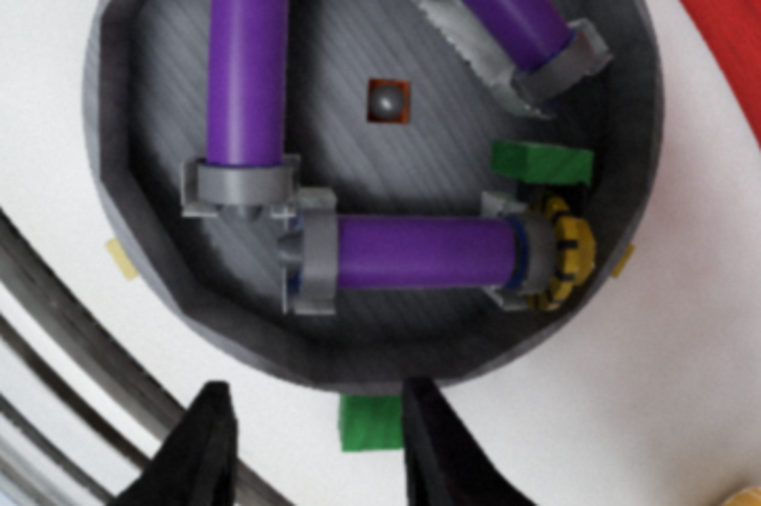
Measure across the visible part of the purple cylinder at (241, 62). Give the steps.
Real size ≈ 1.7 cm
Edges: (208, 61), (285, 64)
Size in the image = √((285 − 208)² + (64 − 61)²) = 77 px
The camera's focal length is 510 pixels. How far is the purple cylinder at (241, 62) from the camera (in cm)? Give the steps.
Distance from the camera = focal length × real size / size in the image = 510 × 1.7 / 77 = 11.3 cm
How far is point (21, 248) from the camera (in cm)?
18.0
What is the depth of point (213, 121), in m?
0.11
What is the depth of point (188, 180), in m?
0.11
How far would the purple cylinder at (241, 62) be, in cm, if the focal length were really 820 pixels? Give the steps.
Distance from the camera = focal length × real size / size in the image = 820 × 1.7 / 77 = 18.1 cm
